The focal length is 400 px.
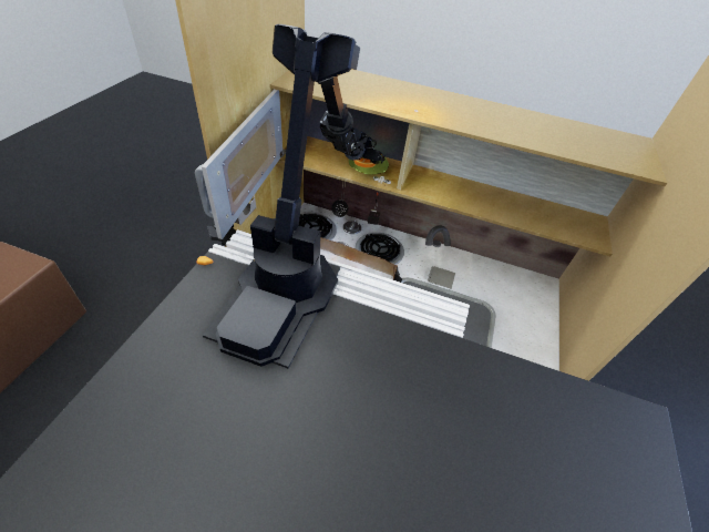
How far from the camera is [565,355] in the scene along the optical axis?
2.942ft

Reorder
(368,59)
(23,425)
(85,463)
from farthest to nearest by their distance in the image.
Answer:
(368,59)
(23,425)
(85,463)

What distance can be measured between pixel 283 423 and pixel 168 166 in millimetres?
2232

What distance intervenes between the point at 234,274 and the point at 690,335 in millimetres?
2079

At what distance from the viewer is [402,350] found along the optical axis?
60.7cm

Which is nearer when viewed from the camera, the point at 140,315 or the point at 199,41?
the point at 199,41

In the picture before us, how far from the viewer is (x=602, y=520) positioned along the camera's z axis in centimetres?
47.2

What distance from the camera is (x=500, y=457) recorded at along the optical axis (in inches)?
20.14

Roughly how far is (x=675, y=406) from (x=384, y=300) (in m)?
1.57

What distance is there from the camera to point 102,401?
51.7cm

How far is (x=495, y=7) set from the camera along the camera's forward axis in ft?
7.04

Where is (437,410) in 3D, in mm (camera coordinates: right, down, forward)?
(112, 196, 547)

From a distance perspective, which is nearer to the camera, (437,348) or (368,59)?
(437,348)

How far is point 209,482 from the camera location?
464 mm

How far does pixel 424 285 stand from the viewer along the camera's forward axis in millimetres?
1043

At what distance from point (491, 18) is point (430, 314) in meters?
2.17

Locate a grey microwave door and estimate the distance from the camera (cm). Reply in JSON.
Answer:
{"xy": [252, 156], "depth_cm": 79.1}

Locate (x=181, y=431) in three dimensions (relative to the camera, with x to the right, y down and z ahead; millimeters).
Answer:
(-215, 206, 500)
